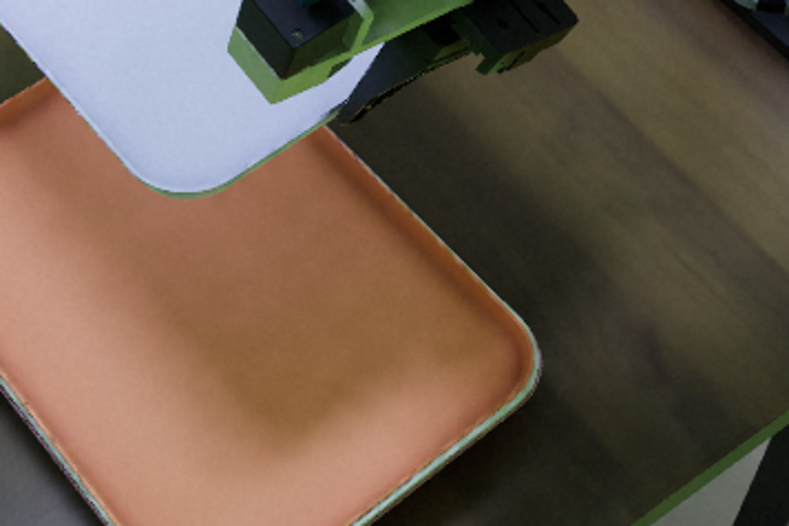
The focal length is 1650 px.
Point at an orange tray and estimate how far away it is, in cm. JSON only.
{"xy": [235, 325], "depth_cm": 84.2}
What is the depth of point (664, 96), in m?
0.96
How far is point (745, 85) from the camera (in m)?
0.96
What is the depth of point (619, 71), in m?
0.97
